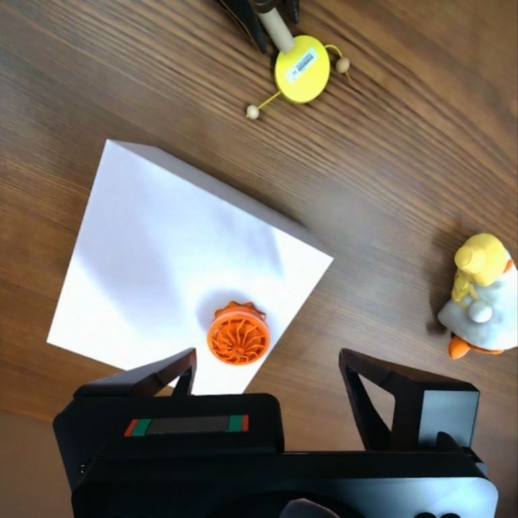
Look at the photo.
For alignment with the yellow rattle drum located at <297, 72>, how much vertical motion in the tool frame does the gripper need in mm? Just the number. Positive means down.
-218

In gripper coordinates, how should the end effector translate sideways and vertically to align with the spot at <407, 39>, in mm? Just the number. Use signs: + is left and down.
-132, -250

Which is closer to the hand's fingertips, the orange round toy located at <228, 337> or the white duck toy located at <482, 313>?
orange round toy

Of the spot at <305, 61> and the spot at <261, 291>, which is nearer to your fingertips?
spot at <261, 291>

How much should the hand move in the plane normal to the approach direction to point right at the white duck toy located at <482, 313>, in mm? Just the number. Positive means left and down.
-231, 13

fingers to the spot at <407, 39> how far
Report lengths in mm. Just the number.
306

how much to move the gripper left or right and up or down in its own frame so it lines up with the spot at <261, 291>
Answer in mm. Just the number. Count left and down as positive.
4, -26

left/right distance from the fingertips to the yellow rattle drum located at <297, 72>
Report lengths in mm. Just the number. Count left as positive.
-29

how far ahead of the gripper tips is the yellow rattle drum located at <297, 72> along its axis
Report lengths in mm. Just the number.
110

